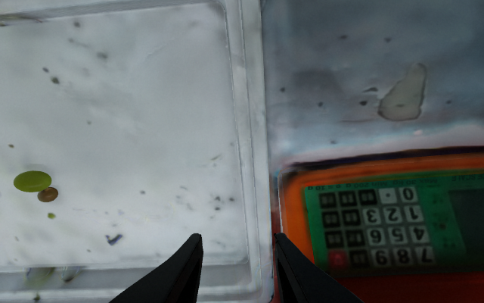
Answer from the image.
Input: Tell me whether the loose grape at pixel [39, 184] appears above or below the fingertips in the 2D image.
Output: Above.
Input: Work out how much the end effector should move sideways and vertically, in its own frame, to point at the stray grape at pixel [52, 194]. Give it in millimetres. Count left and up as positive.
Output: [+179, -34]
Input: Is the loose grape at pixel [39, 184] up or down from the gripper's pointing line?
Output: down
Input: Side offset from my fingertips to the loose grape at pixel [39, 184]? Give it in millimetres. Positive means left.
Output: +183
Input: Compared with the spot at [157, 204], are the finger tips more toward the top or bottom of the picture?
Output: Bottom.
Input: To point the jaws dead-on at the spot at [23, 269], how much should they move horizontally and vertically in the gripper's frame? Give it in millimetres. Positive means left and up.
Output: [+250, -141]
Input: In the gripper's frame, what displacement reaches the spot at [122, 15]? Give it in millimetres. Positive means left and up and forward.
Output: [+87, +119, +104]
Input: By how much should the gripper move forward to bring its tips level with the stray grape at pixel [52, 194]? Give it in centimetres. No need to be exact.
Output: 10
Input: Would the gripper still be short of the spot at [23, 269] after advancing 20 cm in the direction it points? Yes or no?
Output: No.
